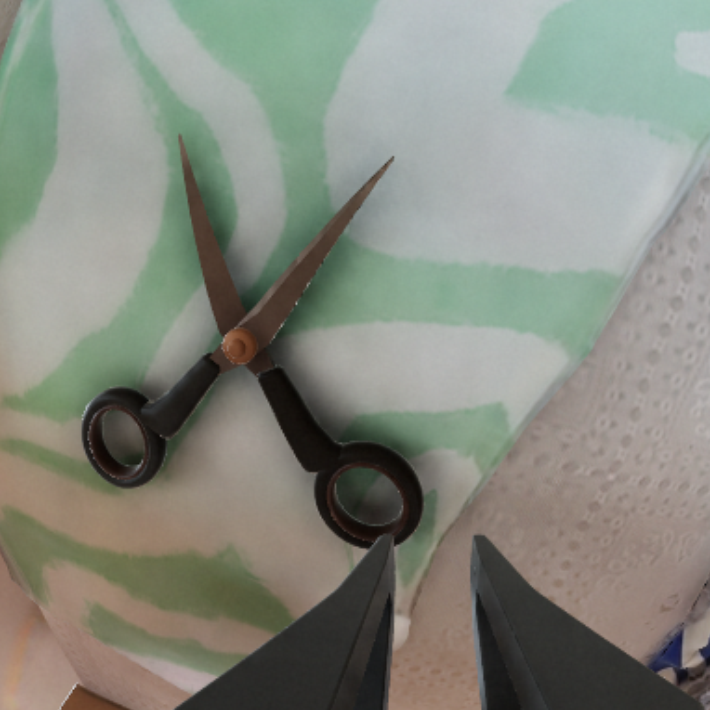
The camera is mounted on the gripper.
**Does the surface at x=471, y=322 fall at a range of less than 70 millimeters from the camera? Return JSON.**
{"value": false}

**What is the distance between the camera and the black handled scissors seen at x=285, y=398? Answer in mm. Return JSON.**
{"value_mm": 121}

**What is the depth value of the surface at x=361, y=339? Answer in mm. Return JSON.**
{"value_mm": 124}

**How distant is the black handled scissors seen at x=285, y=398 from the surface at x=422, y=240? Answer in mm. Return JSON.**
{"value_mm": 54}

**Is the camera more than 200 millimeters away from the surface at x=422, y=240? Return JSON.**
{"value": false}

**The surface at x=361, y=339 is how far from the surface at x=519, y=484? Answer in mm. Return JSON.**
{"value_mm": 67}

**What's the straight distance from the surface at x=578, y=558 over to the surface at x=21, y=132? Answer in mm. Return JSON.**
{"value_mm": 247}

